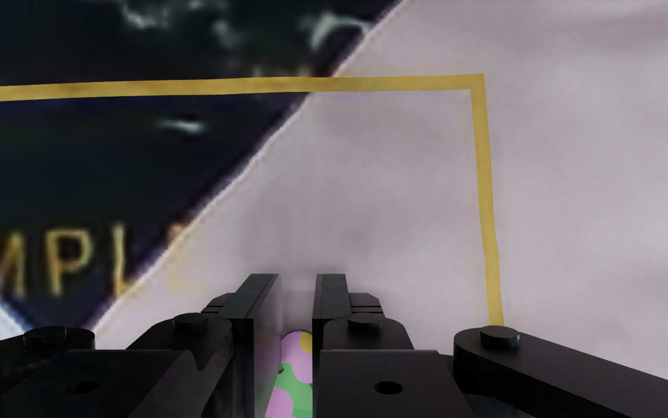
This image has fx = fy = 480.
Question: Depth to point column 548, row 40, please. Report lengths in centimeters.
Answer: 14 cm

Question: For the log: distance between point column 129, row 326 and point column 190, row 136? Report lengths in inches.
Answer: 2 in

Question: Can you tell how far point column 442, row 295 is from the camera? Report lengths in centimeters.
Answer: 14 cm

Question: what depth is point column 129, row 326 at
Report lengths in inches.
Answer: 5 in

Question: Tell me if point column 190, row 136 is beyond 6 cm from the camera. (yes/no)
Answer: yes

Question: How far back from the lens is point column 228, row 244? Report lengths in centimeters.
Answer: 14 cm

